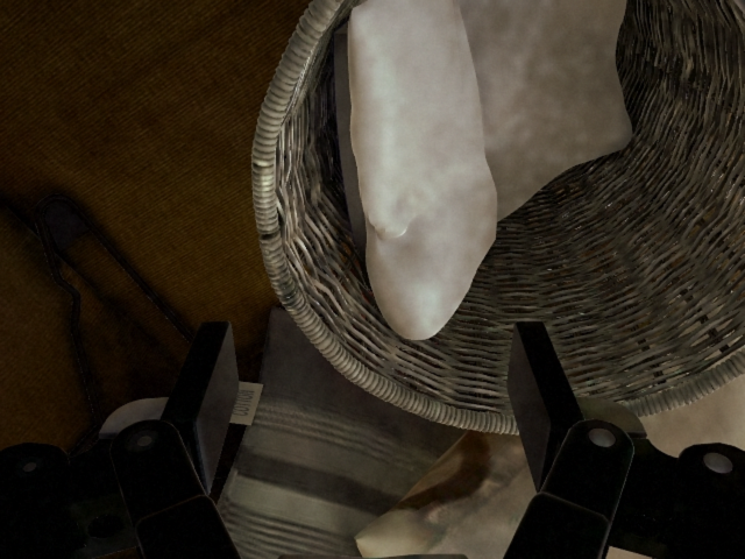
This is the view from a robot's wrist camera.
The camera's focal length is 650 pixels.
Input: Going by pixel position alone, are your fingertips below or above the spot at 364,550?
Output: Above
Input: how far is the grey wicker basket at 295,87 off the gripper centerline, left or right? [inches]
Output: 1.3 inches left
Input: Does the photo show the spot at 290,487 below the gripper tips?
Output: Yes
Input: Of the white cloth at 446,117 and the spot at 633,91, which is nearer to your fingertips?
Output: The white cloth at 446,117
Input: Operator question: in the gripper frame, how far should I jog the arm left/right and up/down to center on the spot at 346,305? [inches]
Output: 0.6 inches left, 3.7 inches down
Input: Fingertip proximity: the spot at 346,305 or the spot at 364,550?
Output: The spot at 346,305
